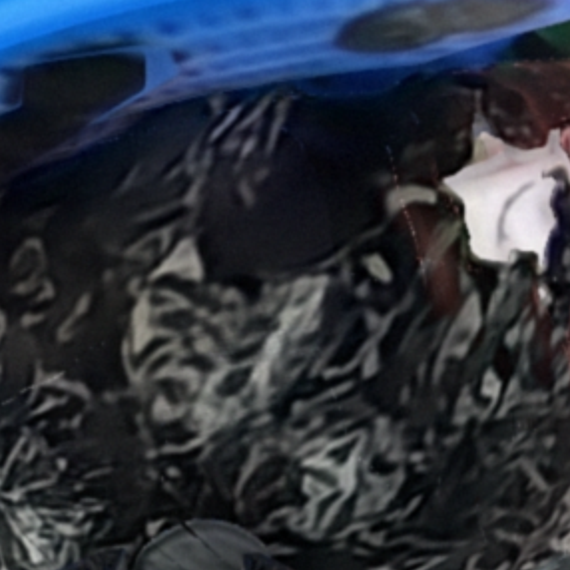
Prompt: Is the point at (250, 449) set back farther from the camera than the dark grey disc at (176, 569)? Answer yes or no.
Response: yes

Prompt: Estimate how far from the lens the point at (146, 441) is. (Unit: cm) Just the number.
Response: 11.9

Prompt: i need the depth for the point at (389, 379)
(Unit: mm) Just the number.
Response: 132

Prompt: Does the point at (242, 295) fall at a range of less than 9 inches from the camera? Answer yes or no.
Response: yes

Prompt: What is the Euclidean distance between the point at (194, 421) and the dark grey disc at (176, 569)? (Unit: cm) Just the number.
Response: 4.3

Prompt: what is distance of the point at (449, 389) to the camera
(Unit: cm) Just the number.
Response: 13.5

